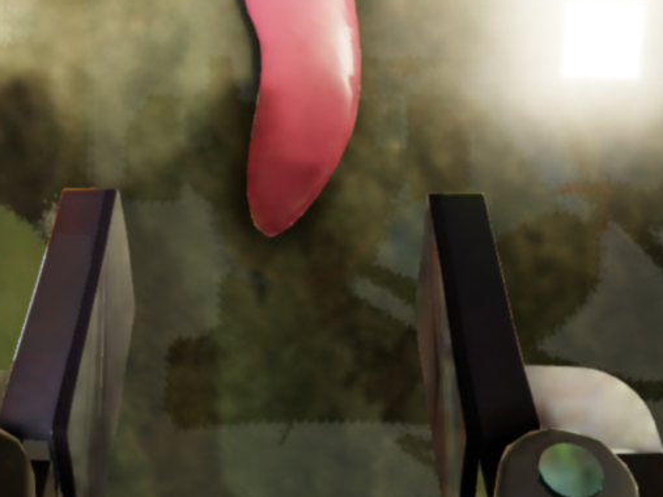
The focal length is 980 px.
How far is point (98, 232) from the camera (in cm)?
11.2
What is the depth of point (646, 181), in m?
0.212
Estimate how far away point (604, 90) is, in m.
0.208
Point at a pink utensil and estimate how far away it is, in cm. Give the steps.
Pixel: (302, 56)
Endpoints: (252, 20), (356, 17)
Apparent span = sqrt((356 - 252)^2 + (20 - 17)^2) = 104 px
Real span: about 2.1 cm
Depth = focal length * real span / apparent span = 980 * 2.1 / 104 = 19.8 cm
